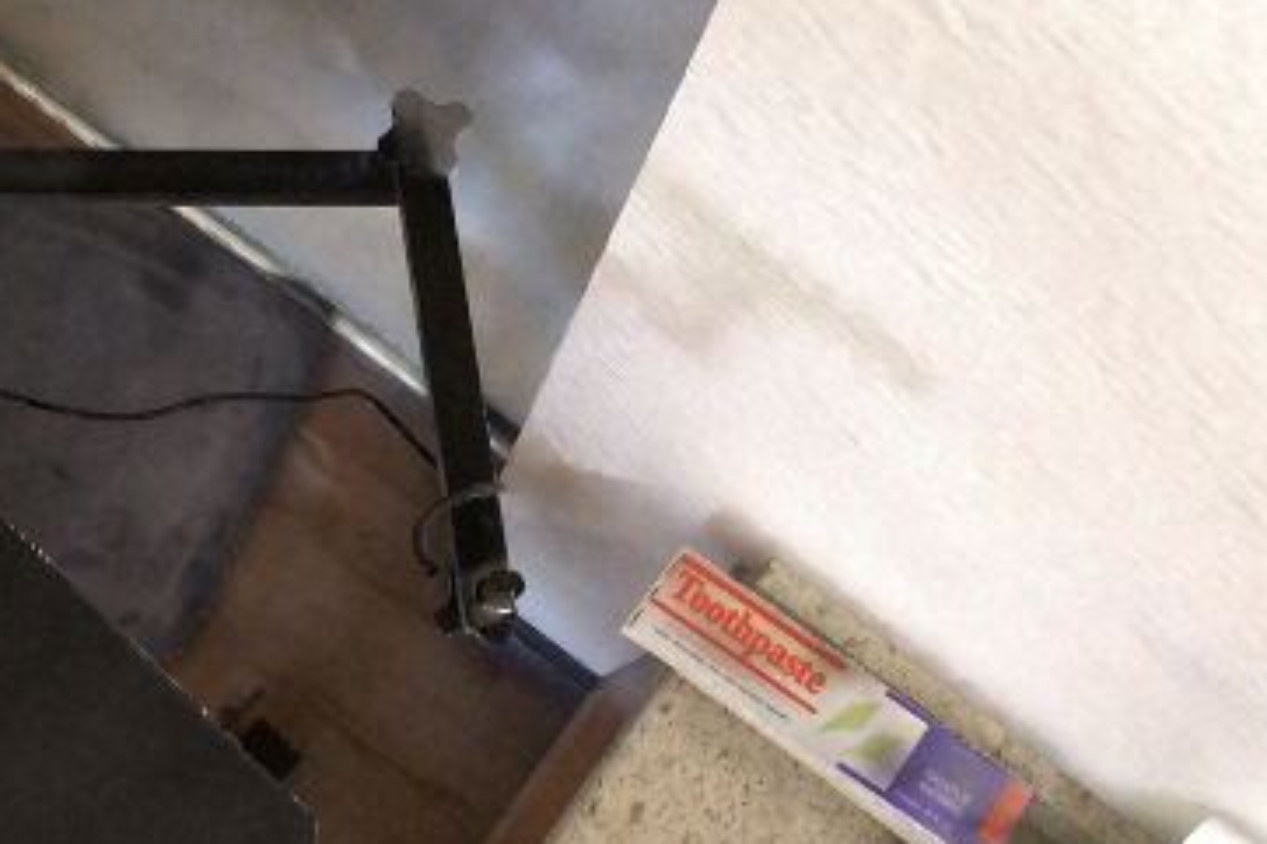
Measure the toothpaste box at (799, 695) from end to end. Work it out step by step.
Physical size ≈ 22.6 cm
Endpoints: (650, 591), (1007, 841)
Apparent size = √((1007 - 650)² + (841 - 591)²) = 436 px
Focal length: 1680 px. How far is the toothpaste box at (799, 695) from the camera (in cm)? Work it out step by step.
Distance from the camera = focal length × physical size / apparent size = 1680 × 22.6 / 436 = 87.1 cm
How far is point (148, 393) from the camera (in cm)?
180.4
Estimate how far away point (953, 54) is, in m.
0.44
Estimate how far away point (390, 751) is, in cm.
174.6
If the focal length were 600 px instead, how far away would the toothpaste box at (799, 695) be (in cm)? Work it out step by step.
Distance from the camera = focal length × physical size / apparent size = 600 × 22.6 / 436 = 31.1 cm
